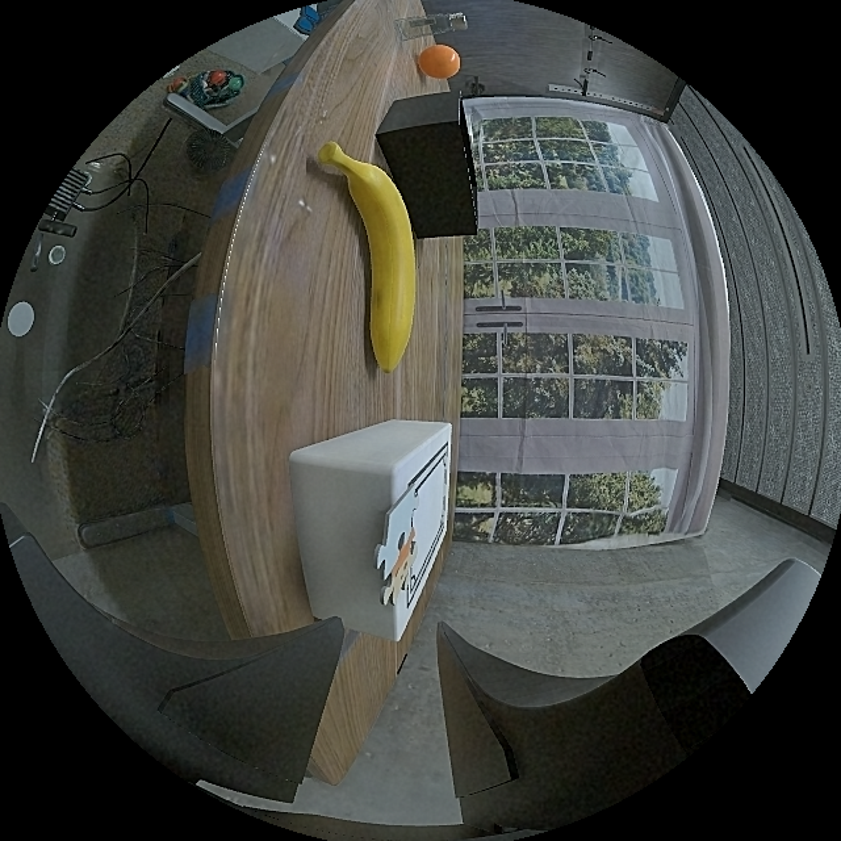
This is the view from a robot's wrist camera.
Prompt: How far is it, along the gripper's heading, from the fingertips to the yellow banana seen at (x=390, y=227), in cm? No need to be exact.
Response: 14 centimetres

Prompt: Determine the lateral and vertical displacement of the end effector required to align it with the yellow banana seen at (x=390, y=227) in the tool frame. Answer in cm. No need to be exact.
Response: 1 centimetre to the left; 19 centimetres up

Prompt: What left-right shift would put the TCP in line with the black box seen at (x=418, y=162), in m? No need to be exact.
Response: 0.01 metres to the right

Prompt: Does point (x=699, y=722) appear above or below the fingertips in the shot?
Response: below

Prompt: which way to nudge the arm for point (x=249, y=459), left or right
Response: left

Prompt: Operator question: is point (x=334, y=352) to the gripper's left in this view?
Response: yes

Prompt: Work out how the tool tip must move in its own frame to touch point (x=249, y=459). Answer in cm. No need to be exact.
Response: 6 centimetres to the left, 6 centimetres up, 3 centimetres forward

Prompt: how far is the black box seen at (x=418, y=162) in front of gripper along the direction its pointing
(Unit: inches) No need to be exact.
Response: 8 inches

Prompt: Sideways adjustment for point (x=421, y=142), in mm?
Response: 13 millimetres to the right

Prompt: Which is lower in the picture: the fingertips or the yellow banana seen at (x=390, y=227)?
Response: the fingertips

